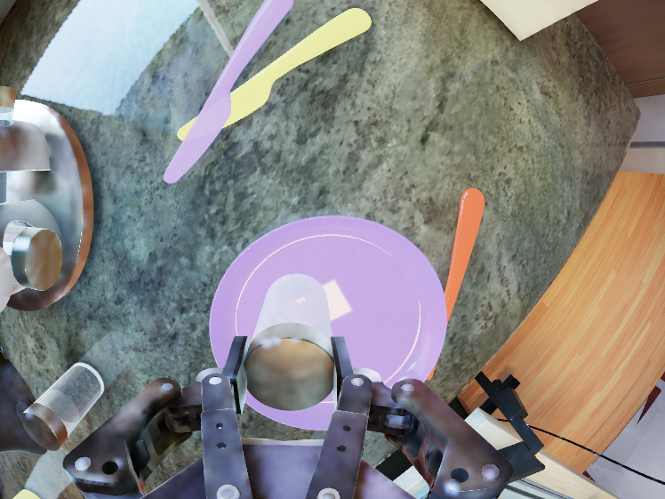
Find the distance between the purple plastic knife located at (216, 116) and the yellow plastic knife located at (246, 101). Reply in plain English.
distance from the purple plastic knife located at (216, 116) to the yellow plastic knife located at (246, 101) is roughly 1.0 inches
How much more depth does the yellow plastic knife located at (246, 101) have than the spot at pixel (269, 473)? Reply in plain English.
In this image, the yellow plastic knife located at (246, 101) is behind the spot at pixel (269, 473) by roughly 5.6 inches.
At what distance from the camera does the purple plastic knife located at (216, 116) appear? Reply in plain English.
The purple plastic knife located at (216, 116) appears at a camera distance of 8.6 inches.
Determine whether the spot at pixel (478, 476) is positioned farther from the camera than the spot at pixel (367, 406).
no
